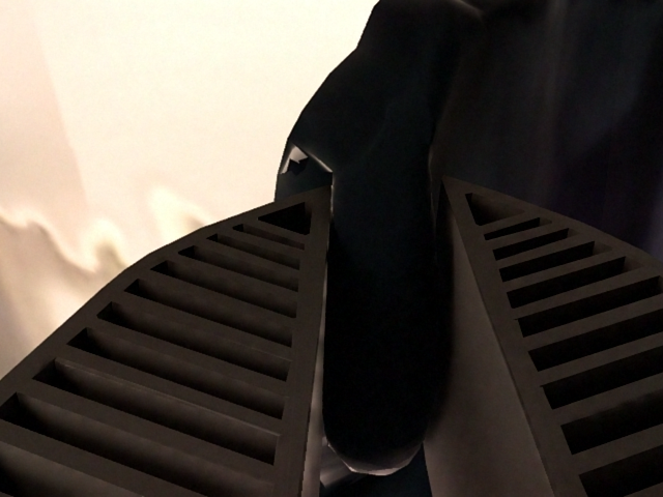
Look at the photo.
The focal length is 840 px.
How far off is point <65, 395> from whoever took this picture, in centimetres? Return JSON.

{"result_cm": 5.0}

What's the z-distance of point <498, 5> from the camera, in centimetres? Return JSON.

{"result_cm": 8.5}

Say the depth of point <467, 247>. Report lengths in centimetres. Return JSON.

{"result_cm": 6.3}

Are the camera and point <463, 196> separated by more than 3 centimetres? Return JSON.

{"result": true}

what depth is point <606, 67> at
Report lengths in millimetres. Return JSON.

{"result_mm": 123}

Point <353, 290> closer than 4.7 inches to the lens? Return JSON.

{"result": true}

